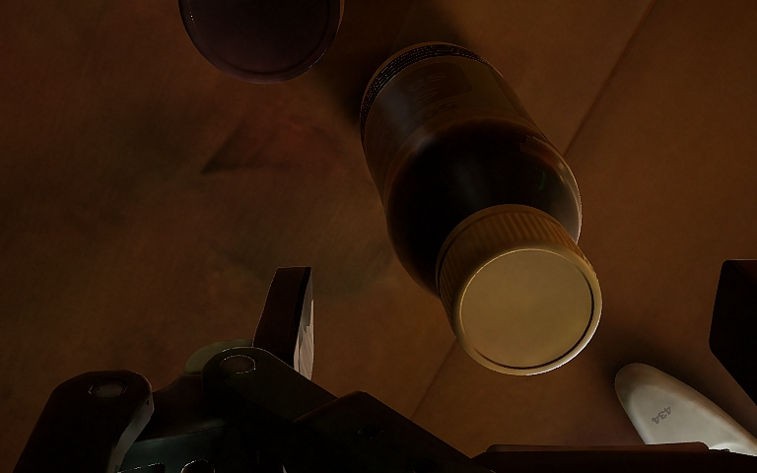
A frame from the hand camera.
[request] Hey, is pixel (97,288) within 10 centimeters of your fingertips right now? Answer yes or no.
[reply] no
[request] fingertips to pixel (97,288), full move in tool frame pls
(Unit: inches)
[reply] Shift 6.6 inches left, 3.6 inches down and 7.7 inches forward.
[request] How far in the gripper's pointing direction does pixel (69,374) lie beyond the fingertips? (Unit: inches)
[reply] About 7.7 inches, forward only.
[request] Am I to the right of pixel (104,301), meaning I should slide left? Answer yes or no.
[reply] yes
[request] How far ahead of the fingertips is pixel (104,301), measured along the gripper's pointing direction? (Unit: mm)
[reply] That'd be 195 millimeters.
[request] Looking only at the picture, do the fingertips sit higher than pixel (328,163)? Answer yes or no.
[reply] No.
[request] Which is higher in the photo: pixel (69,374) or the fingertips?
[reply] In the photo, the fingertips appear higher than pixel (69,374).
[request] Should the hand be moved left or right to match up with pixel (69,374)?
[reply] Confirmed: left.
